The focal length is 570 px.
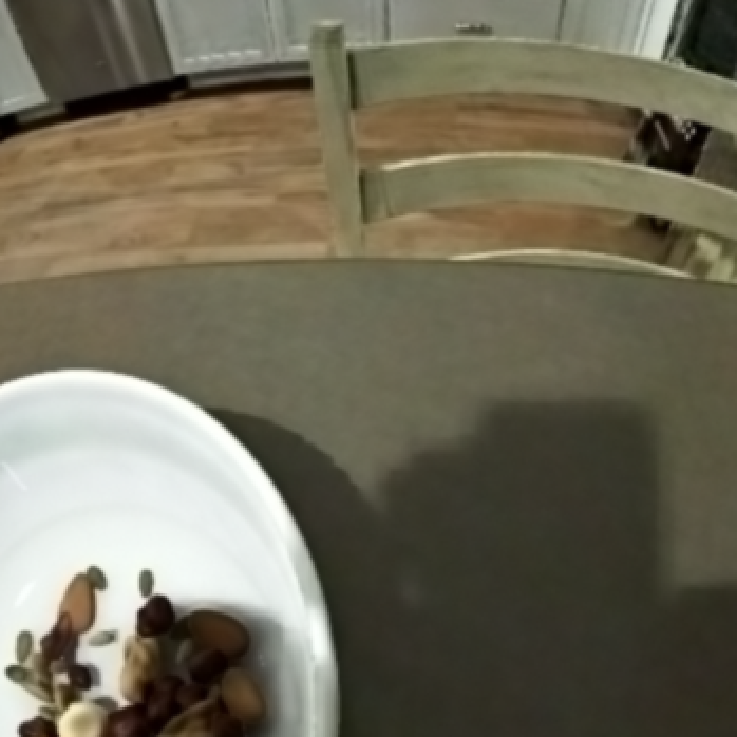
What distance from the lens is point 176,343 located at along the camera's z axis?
240mm

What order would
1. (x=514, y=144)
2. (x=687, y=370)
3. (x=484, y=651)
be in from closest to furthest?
1. (x=484, y=651)
2. (x=687, y=370)
3. (x=514, y=144)

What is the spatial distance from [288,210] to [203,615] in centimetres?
159.7

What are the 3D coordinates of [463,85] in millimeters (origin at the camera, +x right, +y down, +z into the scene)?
(65, -209, 382)

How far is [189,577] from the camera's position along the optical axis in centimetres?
16.3

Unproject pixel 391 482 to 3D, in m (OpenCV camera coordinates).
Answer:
(0.008, 0.040, 0.198)

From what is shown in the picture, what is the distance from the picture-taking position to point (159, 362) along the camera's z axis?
235mm

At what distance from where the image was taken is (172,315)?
24.8 centimetres

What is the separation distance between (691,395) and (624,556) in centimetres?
7.8

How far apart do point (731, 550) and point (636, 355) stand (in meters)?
0.089

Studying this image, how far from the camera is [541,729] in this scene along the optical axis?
148 mm

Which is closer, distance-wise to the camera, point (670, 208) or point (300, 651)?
point (300, 651)

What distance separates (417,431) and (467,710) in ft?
0.329

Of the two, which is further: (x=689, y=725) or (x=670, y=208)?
(x=670, y=208)

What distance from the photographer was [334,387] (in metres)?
0.221

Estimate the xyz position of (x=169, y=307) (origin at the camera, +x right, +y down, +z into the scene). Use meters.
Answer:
(-0.091, -0.029, 0.251)

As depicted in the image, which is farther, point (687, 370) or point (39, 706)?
point (687, 370)

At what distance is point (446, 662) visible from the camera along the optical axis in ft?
0.534

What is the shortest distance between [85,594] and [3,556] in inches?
1.36

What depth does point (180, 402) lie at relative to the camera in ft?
0.445

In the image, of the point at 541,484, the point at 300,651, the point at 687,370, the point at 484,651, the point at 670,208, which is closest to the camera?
the point at 300,651

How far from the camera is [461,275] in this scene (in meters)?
0.248

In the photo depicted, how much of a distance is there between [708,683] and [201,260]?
1.579 meters
